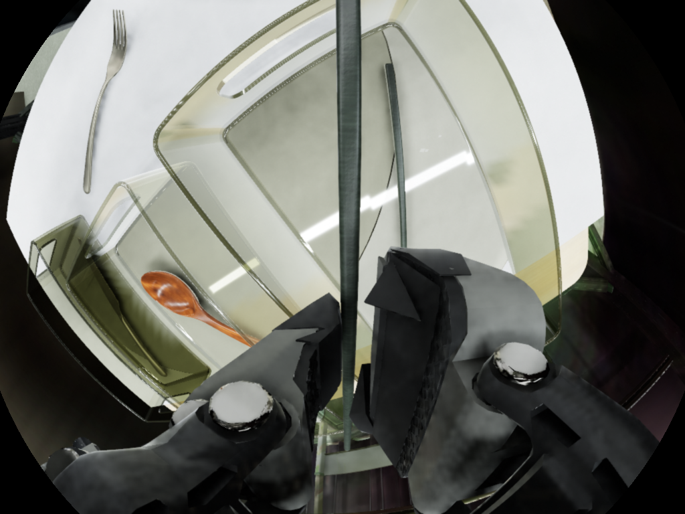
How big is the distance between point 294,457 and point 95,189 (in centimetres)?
30.1

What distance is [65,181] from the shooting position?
15.6 cm

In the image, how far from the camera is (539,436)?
16 mm

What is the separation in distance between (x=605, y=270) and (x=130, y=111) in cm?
139.0

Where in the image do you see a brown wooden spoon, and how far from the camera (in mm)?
[154, 282], 199 mm

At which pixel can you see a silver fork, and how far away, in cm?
[92,130], 13.3 cm

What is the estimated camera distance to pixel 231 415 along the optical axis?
0.86 inches

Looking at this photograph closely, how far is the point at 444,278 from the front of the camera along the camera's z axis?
3.7 cm

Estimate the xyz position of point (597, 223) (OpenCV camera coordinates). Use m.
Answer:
(1.352, -0.179, 0.851)

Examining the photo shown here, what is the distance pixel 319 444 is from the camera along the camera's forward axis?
48.60 inches

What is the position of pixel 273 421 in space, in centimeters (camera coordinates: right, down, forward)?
(-0.8, 1.8, 2.4)

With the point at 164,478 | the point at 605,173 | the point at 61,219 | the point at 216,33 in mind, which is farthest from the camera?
the point at 605,173

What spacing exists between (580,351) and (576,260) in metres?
0.869

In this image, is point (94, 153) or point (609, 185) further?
point (609, 185)

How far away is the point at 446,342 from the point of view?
1.36 inches

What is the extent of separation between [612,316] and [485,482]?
1318 mm

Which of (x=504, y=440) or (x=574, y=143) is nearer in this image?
(x=504, y=440)

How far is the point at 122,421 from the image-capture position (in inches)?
29.25

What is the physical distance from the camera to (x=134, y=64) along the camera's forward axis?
11.7 centimetres
